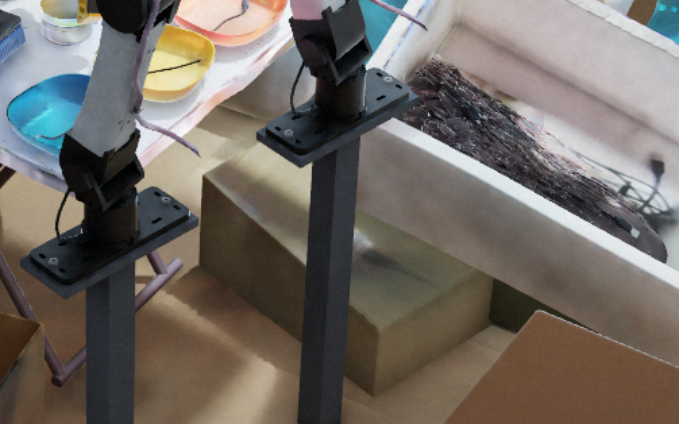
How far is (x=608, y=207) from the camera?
13.085ft

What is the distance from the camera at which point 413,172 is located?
3890 mm

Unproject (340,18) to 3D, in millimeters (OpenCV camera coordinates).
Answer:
(2, -238, 3596)

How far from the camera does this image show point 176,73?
3.737m

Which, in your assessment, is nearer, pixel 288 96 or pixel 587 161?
pixel 587 161

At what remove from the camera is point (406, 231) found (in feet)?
13.302

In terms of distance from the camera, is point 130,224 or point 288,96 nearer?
point 130,224

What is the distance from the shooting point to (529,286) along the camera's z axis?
3.984 meters

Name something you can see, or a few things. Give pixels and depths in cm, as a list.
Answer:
- black cables [443,104]: 397.2 cm

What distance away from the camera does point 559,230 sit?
379.9 centimetres

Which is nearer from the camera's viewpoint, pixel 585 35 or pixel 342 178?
pixel 342 178

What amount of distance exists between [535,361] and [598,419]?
124 millimetres

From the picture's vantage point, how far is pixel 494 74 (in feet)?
13.558

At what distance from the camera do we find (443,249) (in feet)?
13.236

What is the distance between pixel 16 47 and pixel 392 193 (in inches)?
22.31

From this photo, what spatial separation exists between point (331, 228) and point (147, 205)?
13.43 inches

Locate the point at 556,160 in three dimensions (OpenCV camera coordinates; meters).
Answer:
(0.300, -0.072, 4.035)

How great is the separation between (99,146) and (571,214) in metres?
0.731
